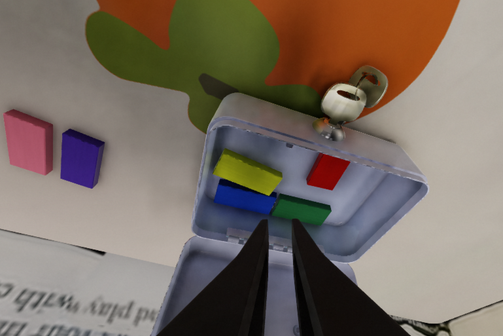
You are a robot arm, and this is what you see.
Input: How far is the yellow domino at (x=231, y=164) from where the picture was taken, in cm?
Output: About 14.4 cm.
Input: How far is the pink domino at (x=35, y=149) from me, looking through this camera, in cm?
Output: About 14.0 cm.
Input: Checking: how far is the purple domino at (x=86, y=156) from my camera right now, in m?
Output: Around 0.144 m.
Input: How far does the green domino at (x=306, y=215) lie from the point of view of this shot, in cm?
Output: Roughly 17.6 cm.
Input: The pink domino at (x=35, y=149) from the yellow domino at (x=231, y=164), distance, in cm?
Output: Estimated: 12.7 cm.
